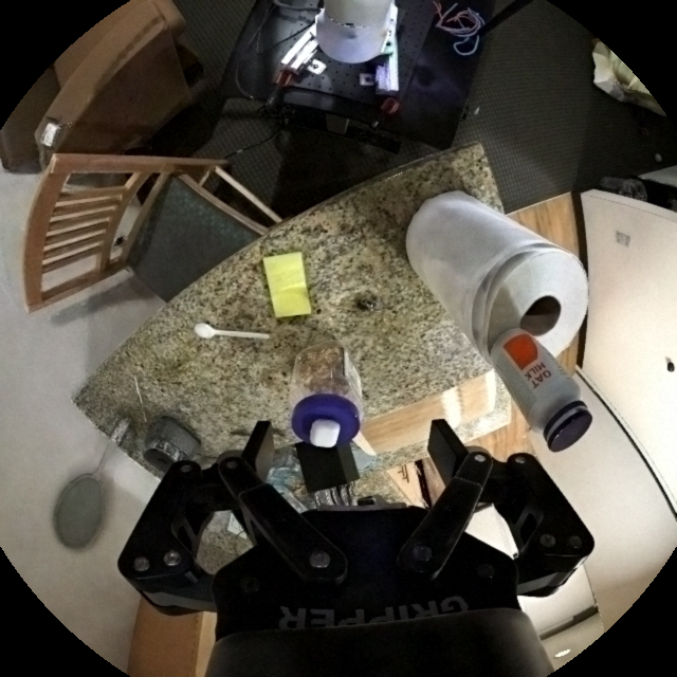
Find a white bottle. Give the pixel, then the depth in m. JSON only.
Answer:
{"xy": [535, 401], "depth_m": 0.150}

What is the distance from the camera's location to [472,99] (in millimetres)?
906

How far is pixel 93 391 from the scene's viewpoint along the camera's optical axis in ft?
2.047

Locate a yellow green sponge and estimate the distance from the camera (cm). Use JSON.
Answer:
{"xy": [294, 289], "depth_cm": 46.3}

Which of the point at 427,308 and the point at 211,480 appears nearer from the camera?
the point at 211,480

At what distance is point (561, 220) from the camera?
3.988 ft

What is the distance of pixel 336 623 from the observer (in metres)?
0.037

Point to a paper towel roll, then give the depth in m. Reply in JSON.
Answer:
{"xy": [525, 291], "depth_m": 0.188}

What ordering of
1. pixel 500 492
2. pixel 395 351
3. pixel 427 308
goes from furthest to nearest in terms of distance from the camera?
pixel 395 351
pixel 427 308
pixel 500 492

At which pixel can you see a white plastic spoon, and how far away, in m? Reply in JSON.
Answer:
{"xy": [203, 331], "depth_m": 0.516}

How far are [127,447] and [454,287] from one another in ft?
3.285

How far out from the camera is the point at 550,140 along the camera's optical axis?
3.121 ft

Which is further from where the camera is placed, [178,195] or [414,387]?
[178,195]

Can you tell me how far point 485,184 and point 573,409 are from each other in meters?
0.414

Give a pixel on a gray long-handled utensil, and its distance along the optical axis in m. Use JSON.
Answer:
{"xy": [80, 501], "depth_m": 0.416}

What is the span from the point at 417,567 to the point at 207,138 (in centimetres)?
160.7

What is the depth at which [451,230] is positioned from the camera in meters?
0.270

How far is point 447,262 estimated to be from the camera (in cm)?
25.0

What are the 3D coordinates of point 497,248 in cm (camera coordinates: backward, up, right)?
(-19.0, 7.4, 13.1)

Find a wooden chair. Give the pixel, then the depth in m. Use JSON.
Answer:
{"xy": [204, 236], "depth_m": 0.735}

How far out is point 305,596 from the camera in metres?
0.045

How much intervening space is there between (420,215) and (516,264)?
0.245 metres

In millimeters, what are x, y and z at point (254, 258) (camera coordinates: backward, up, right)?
(-452, 140, -148)
